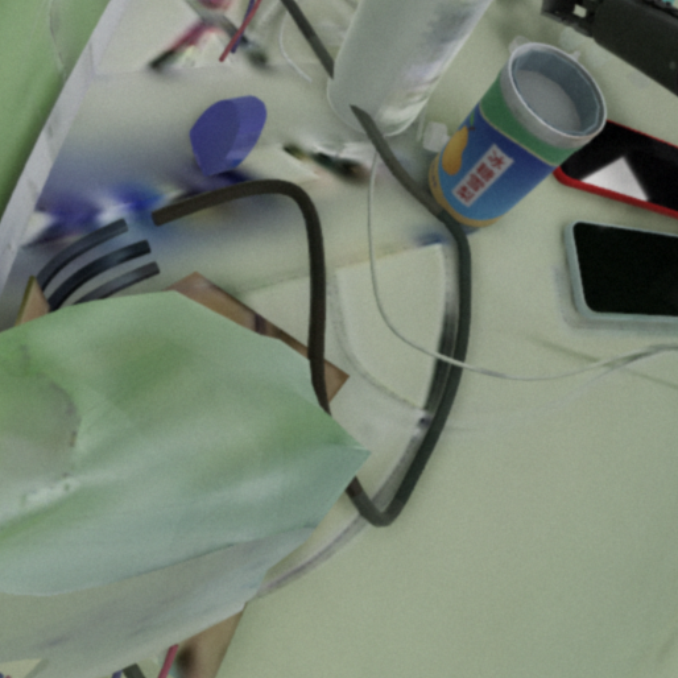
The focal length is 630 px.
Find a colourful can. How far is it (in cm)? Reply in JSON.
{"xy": [476, 170], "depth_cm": 35.7}
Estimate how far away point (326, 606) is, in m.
0.31
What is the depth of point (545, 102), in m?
0.33
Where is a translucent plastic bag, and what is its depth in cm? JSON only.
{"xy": [184, 443], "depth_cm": 13.2}
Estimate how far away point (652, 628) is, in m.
0.33
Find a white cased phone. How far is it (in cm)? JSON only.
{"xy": [633, 267], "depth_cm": 41.6}
